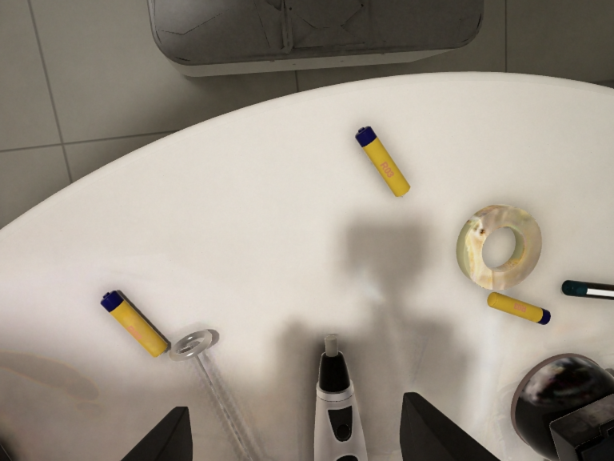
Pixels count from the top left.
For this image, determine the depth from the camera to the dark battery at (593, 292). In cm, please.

29.1 cm

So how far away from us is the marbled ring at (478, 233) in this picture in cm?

26.7 cm

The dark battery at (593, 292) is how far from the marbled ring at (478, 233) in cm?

9.0 cm

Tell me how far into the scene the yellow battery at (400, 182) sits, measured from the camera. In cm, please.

25.1 cm

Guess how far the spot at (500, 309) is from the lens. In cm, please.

28.2 cm

